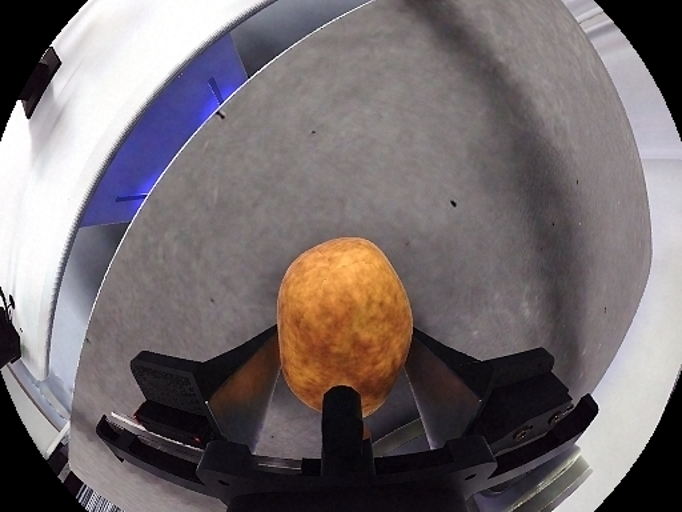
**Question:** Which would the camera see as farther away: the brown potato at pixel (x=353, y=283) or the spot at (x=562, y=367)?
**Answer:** The spot at (x=562, y=367).

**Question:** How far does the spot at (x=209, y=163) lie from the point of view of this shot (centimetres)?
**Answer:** 12.3 centimetres.

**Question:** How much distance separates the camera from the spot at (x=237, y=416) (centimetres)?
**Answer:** 6.8 centimetres.

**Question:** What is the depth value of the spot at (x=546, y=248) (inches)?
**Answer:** 6.8 inches.

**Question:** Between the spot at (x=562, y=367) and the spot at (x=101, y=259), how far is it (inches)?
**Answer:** 59.3 inches.

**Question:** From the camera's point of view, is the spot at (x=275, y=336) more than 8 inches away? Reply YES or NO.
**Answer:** NO.

